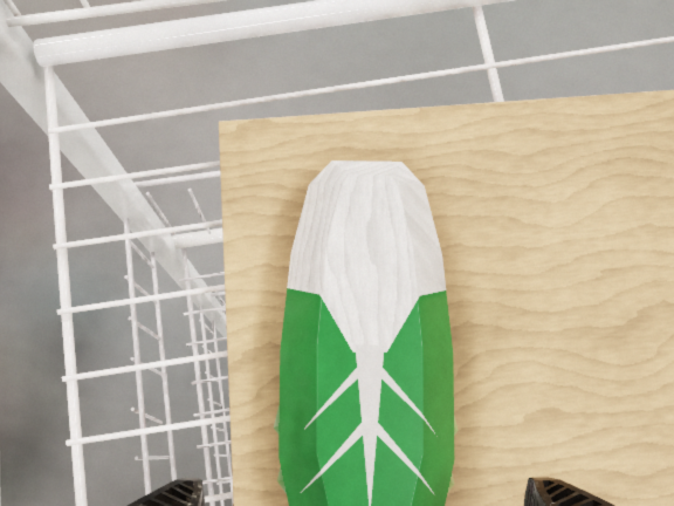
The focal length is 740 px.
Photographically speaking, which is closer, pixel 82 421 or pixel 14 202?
pixel 82 421

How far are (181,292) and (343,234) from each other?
0.237ft

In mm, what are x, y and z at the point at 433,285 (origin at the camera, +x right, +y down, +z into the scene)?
(28, 9, 214)

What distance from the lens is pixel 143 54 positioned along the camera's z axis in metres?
1.223

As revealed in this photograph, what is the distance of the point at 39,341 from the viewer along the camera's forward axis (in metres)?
1.099

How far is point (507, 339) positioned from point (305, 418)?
0.244 ft

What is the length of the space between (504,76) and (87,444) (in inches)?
34.38

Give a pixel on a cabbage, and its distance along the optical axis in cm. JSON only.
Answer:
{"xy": [376, 239], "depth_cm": 20.8}

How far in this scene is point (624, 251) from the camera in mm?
243

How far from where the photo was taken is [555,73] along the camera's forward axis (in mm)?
1227

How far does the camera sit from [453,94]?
121.4 centimetres

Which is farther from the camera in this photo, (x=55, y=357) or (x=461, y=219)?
(x=55, y=357)

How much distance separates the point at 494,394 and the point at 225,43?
43.33 inches

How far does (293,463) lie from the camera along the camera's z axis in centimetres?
20.3

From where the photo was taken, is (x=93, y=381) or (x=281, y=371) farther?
(x=93, y=381)

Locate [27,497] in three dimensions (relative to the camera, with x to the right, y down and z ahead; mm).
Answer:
(-443, 349, 1042)

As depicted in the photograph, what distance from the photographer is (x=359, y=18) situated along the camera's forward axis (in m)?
0.276

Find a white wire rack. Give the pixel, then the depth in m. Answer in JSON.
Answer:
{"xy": [52, 101], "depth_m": 0.271}

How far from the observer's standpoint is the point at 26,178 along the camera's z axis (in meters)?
1.164
